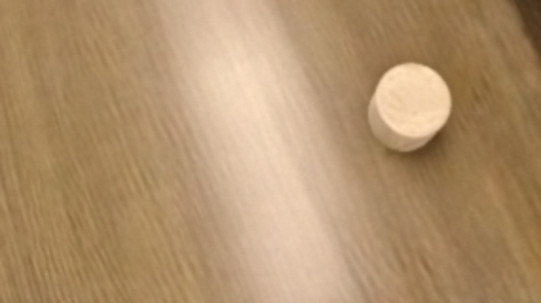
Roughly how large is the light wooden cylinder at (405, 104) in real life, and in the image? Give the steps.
True size ≈ 2.9 cm
Opposite edges: (380, 79), (435, 134)
Apparent size = √((435 - 380)² + (134 - 79)²) = 78 px
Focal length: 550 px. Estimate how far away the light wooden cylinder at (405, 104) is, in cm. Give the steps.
Depth = focal length · true size / apparent size = 550 · 2.9 / 78 = 20.4 cm
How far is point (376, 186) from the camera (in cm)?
23.0
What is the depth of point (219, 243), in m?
0.225
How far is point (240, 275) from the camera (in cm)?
22.3
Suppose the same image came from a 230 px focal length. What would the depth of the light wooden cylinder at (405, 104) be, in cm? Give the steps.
Depth = focal length · true size / apparent size = 230 · 2.9 / 78 = 8.6 cm
